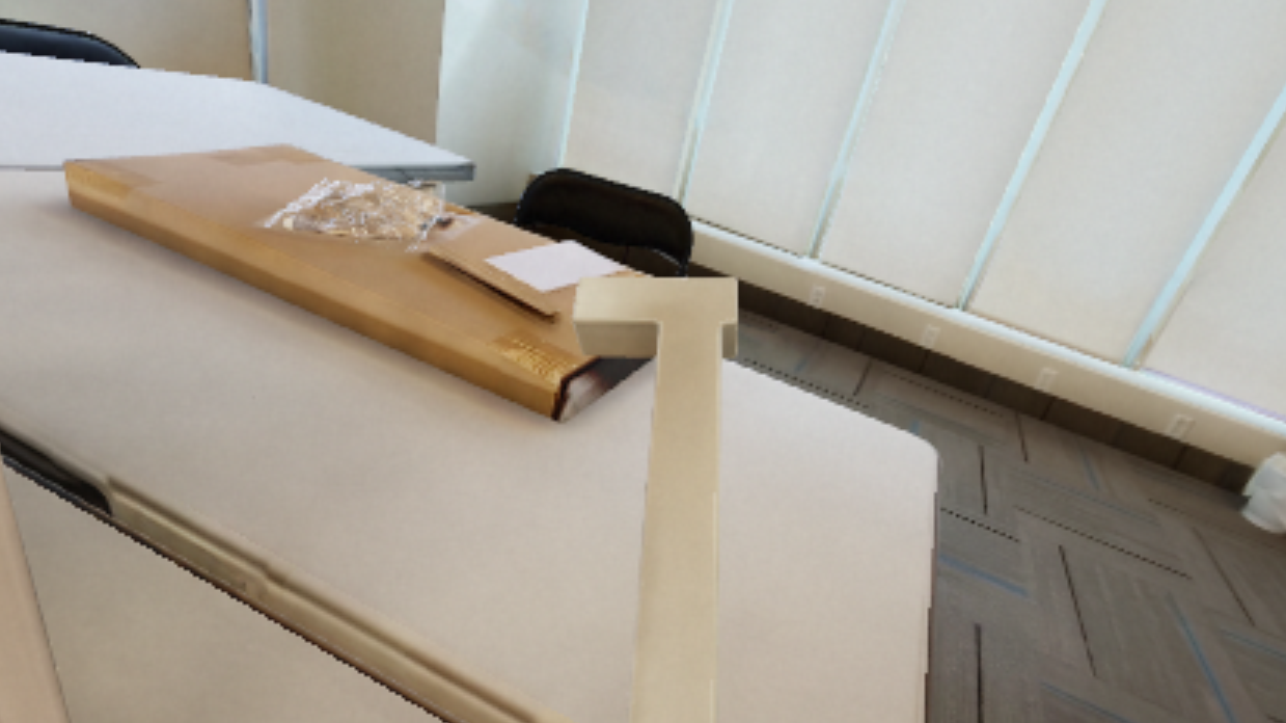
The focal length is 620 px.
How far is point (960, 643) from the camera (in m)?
1.612
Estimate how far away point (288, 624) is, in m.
0.353
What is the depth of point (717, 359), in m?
0.151
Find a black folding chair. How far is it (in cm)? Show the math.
Location: (614, 219)
Edge pixels: (523, 190), (694, 242)
Size in the image = sqrt((694 - 523)^2 + (242 - 190)^2) = 179 px
Actual size ≈ 44.2 cm
Depth = focal length * actual size / size in the image = 620 * 44.2 / 179 = 153.1 cm
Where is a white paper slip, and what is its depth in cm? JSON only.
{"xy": [558, 275], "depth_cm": 79.2}
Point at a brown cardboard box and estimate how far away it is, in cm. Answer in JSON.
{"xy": [160, 204], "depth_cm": 70.9}
